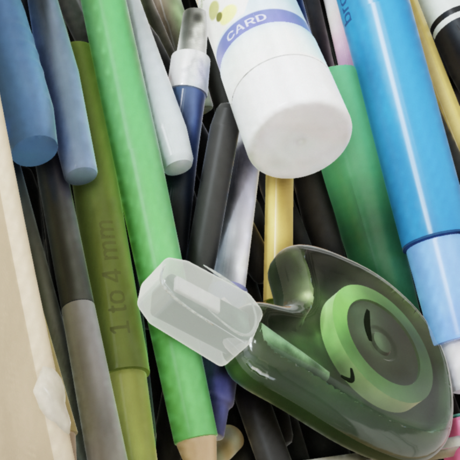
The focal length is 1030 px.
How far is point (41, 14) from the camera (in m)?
0.231
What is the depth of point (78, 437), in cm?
18.8
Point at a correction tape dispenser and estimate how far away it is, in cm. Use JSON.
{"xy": [329, 372], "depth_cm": 20.6}
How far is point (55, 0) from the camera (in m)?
0.235
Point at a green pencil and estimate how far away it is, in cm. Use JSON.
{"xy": [127, 115], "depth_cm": 22.3}
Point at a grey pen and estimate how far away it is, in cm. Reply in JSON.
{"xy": [91, 349], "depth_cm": 19.3}
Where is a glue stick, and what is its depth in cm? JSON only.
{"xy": [268, 22], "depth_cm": 23.1}
